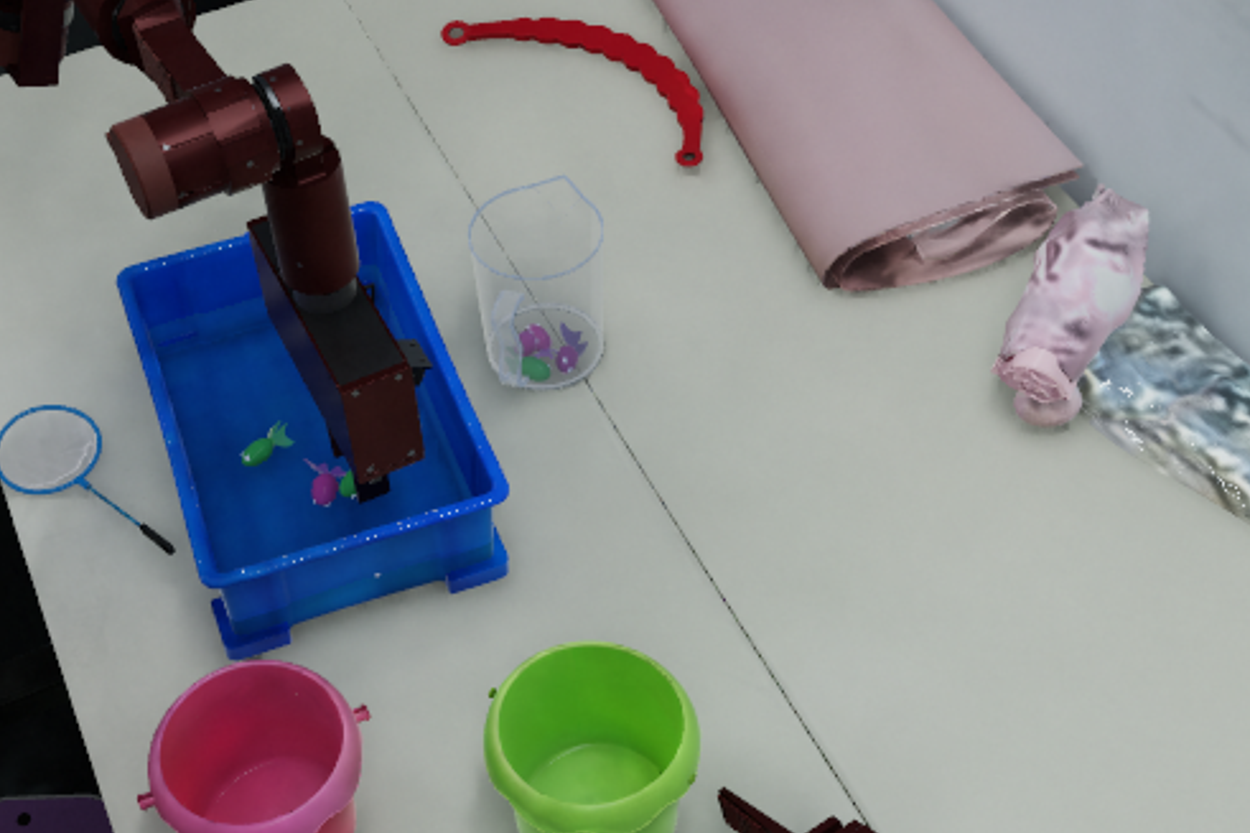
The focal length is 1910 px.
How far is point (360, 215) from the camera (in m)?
1.36
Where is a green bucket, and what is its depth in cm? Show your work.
Position in the image: (556, 719)
Opposite edges: (512, 803), (693, 705)
Span in the image = √((693 - 512)² + (803 - 705)²) = 206 px
True span ≈ 11.4 cm
Depth = focal length × true span / span in the image = 1910 × 11.4 / 206 = 105.7 cm
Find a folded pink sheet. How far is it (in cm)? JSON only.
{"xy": [747, 1], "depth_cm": 156.0}
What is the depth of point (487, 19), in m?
1.64
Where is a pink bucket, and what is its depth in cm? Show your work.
Position in the image: (258, 798)
Opposite edges: (150, 751), (353, 799)
Span in the image = √((353 - 150)² + (799 - 751)²) = 209 px
True span ≈ 11.6 cm
Depth = focal length × true span / span in the image = 1910 × 11.6 / 209 = 106.0 cm
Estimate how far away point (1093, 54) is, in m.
1.36
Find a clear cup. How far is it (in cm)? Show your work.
Position in the image: (561, 309)
Opposite edges: (535, 183), (535, 389)
Span in the image = 389 - 183 = 206 px
True span ≈ 14.5 cm
Depth = focal length × true span / span in the image = 1910 × 14.5 / 206 = 134.4 cm
